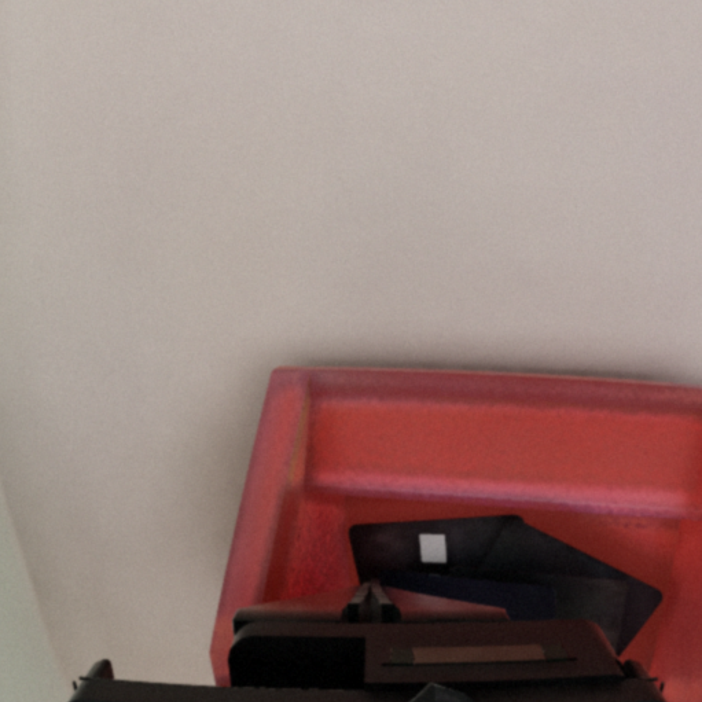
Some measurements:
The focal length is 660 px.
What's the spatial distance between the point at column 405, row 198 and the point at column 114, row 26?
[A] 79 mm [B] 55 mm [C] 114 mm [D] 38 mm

[C] 114 mm

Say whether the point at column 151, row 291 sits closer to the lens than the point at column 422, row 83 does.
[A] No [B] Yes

[A] No

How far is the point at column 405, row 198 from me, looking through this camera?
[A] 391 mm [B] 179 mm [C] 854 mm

[B] 179 mm

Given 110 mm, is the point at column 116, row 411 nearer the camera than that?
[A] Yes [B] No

[B] No

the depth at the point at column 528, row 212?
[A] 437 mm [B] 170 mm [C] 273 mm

[B] 170 mm

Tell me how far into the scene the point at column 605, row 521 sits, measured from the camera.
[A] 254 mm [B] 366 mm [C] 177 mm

[C] 177 mm

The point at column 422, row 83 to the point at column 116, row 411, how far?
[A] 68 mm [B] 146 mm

[B] 146 mm

